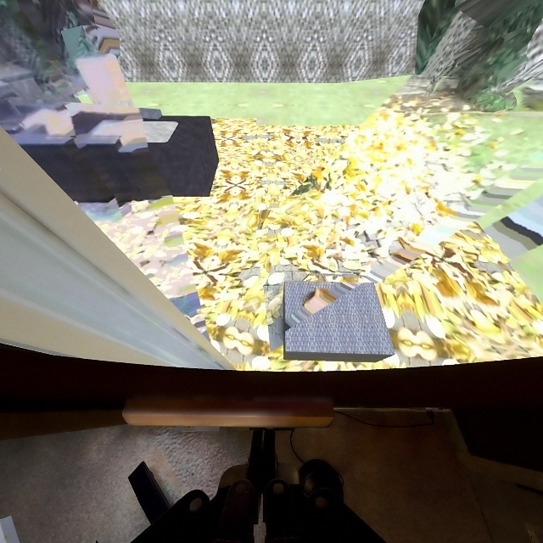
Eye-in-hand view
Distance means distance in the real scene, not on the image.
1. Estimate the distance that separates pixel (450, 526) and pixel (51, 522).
179.1 cm.
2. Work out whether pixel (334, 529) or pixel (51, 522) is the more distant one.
Pixel (51, 522).
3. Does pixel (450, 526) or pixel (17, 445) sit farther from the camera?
Pixel (17, 445).
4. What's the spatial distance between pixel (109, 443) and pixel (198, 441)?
47.0 cm.
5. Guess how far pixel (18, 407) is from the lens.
12.6 cm.
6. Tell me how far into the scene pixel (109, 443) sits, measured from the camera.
107.1 cm.
